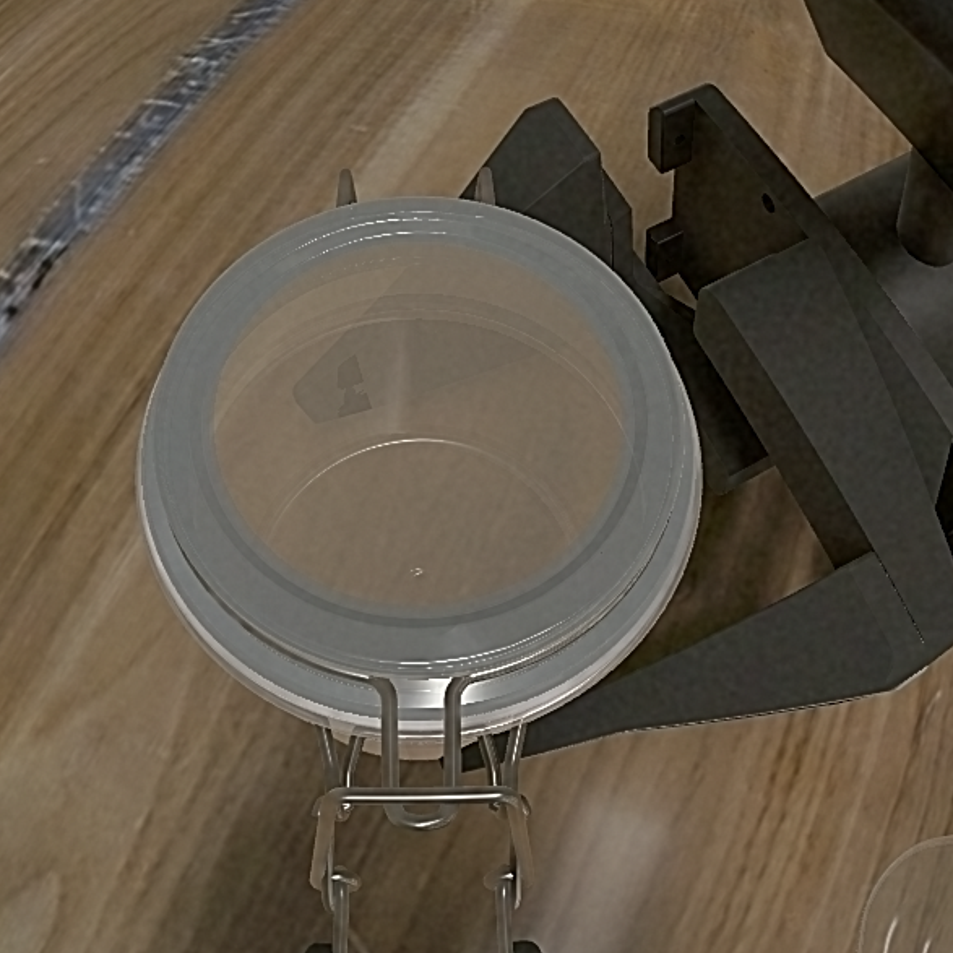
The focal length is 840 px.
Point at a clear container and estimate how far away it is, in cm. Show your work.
Pixel: (383, 393)
Endpoints: (136, 489), (610, 672)
Apparent size = √((610 − 136)² + (672 − 489)²) = 508 px
Real size ≈ 6.5 cm
Distance from the camera = focal length × real size / apparent size = 840 × 6.5 / 508 = 10.7 cm
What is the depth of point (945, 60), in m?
0.063
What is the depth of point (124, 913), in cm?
14.4
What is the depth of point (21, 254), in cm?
23.4
